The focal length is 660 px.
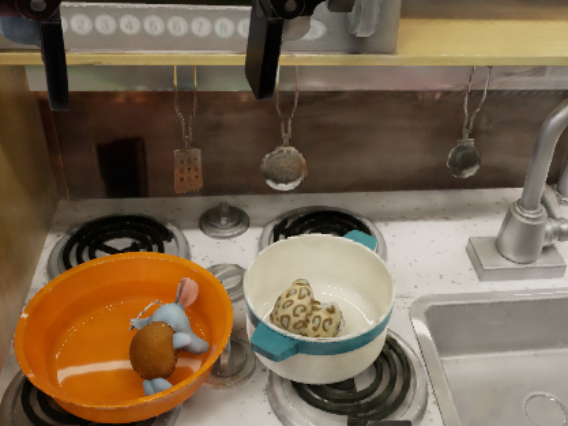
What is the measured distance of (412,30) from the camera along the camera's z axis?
1.762ft

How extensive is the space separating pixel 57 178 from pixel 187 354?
28.9 centimetres

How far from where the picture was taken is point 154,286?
0.593 metres

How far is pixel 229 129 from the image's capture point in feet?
2.346

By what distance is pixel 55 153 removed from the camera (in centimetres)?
71.3

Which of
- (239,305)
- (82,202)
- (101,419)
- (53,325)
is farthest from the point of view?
(82,202)

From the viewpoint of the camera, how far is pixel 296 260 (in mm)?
596

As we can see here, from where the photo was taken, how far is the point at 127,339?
1.843 feet

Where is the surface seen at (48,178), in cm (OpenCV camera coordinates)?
(-24.3, -3.6, 70.8)

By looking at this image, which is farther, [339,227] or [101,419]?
[339,227]

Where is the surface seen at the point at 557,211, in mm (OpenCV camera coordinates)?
(286, -1, 664)

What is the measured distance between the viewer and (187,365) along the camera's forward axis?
21.36 inches

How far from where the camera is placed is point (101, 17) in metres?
0.467

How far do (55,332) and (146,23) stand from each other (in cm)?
25.9

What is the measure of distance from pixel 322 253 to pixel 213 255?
0.444ft

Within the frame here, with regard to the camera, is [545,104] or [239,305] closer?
[239,305]

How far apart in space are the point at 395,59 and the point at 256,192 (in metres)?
0.310

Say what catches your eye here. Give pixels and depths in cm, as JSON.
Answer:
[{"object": "white pot", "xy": [339, 266], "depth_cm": 59.8}, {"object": "hanging ladle", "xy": [459, 155], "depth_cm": 68.9}, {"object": "faucet", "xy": [540, 256], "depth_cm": 65.9}]
